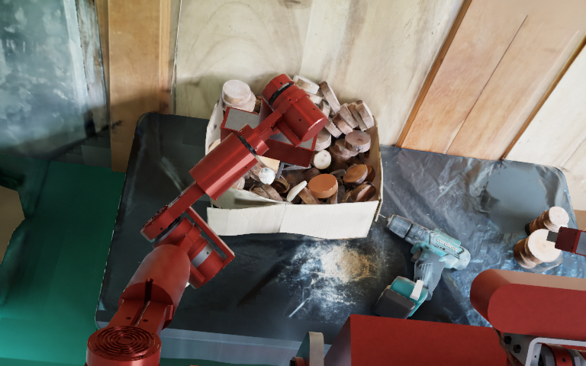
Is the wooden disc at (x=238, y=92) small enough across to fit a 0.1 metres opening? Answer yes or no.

yes

